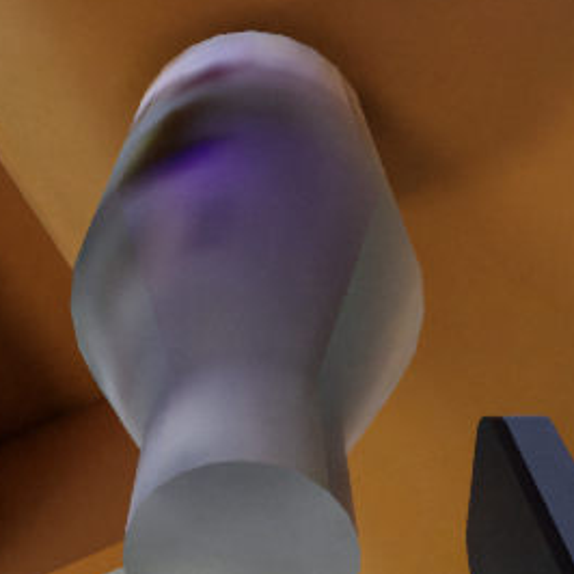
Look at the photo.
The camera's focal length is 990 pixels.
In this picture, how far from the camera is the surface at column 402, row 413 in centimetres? around 27.8 centimeters
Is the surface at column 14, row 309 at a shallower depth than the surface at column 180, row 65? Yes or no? no
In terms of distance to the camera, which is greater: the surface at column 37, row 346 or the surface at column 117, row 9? the surface at column 37, row 346
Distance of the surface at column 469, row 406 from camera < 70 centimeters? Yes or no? yes
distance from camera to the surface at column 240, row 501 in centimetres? around 10.4 centimeters
